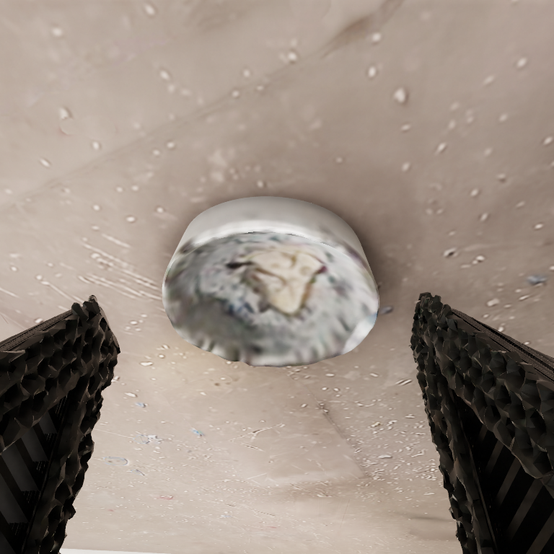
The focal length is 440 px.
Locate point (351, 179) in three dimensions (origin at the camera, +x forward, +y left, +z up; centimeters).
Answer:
(9.4, -1.6, 2.1)

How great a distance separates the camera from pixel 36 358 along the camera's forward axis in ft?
0.237

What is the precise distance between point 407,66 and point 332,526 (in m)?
0.275

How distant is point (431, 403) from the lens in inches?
3.77

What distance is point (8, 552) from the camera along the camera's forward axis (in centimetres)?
7.3

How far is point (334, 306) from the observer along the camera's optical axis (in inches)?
4.49

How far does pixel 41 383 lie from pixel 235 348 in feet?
0.179

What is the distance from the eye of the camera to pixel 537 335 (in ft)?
0.429

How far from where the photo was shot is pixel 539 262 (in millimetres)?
110

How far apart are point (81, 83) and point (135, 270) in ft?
0.157

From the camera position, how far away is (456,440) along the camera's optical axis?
8.3 centimetres

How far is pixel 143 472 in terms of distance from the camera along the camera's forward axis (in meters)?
0.217

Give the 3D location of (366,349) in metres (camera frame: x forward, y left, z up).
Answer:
(0.138, -0.028, -0.023)

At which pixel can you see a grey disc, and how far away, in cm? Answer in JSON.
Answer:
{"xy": [245, 270], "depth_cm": 11.2}

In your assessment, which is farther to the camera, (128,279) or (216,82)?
(128,279)

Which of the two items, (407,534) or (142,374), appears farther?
(407,534)

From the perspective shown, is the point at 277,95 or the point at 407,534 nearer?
the point at 277,95
